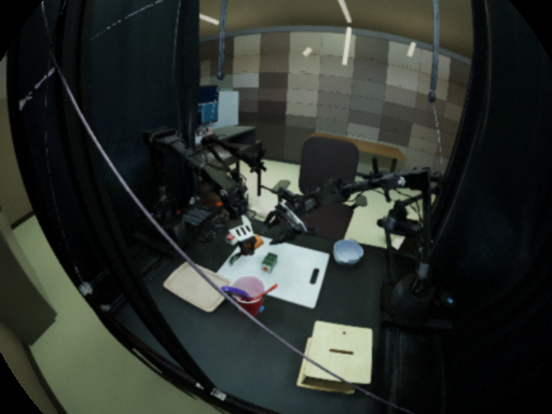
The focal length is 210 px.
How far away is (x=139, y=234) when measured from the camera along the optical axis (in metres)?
0.812

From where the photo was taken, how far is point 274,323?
1.861 feet

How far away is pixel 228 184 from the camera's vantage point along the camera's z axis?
0.546 metres

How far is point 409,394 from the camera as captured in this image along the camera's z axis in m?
0.335

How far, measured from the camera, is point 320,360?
37.5 cm

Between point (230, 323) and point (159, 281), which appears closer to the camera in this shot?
point (230, 323)

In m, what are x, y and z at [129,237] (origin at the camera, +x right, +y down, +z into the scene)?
(-0.667, 0.140, 0.817)

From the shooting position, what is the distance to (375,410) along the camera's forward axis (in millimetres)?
317

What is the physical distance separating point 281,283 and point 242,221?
266 millimetres

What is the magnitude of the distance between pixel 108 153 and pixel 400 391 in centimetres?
122.1

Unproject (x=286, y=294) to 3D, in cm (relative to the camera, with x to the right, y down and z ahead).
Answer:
(3.3, 28.6, 65.9)

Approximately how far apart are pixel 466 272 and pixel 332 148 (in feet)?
4.035

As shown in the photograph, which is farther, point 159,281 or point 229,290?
point 159,281

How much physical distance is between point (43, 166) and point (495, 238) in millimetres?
1381

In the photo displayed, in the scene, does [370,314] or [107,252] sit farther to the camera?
[370,314]

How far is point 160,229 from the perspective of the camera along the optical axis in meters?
0.074

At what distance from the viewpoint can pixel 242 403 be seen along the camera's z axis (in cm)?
34.3

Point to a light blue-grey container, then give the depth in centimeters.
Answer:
[352,249], 84.9 centimeters
